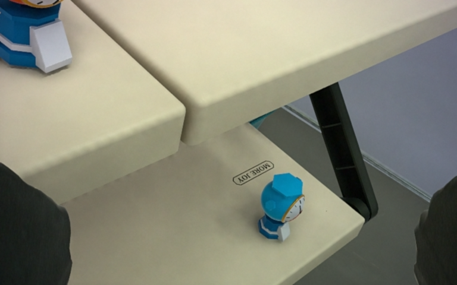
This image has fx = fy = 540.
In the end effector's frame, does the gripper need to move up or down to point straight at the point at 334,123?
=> For pointing at the point at 334,123, the required vertical shift in the gripper's own frame is down.
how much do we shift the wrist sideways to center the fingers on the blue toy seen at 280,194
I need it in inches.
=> Something like 1.3 in to the right.
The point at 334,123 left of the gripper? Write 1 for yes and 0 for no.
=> 0
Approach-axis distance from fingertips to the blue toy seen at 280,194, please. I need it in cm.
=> That'd be 24.1 cm.
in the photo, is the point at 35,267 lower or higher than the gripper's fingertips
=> The point at 35,267 is lower in the photo.
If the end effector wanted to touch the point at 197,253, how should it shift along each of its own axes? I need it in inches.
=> In the end effector's own frame, reaching the point at 197,253 takes a move of 0.9 in to the left, 6.8 in down and 9.1 in forward.
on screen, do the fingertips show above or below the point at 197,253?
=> In the 2D image, the fingertips are above the point at 197,253.
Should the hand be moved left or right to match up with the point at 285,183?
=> Pretty sure it's right.
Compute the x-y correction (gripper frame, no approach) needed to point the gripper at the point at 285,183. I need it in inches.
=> Go 1.4 in to the right and 4.9 in down.
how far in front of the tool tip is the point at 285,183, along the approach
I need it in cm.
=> The point at 285,183 is 24.5 cm ahead.
